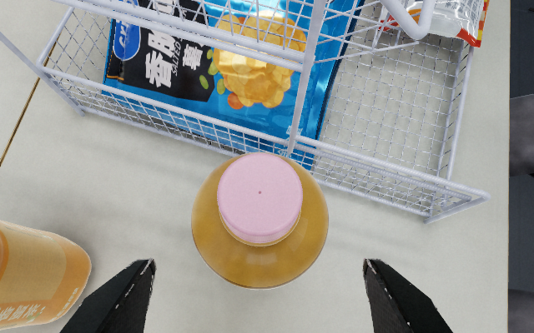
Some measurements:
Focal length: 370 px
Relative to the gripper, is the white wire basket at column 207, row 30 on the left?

yes

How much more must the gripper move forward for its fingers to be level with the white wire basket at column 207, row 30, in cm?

8.8

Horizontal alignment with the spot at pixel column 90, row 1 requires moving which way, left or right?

left

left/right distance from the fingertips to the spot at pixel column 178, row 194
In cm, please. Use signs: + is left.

6.8

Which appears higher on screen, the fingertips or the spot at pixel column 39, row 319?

the fingertips

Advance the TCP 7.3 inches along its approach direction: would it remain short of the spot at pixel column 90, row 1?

no

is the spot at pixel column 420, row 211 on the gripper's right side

yes

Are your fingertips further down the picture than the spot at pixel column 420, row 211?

yes

